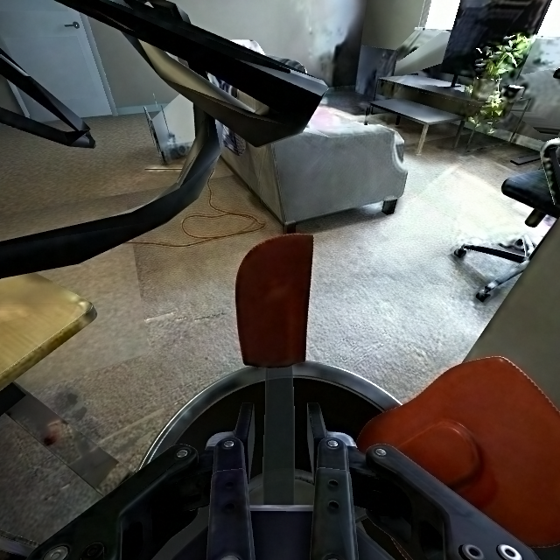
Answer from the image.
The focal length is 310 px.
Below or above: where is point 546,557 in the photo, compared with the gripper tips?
below
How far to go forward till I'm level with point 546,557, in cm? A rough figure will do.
5
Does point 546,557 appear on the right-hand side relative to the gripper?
yes
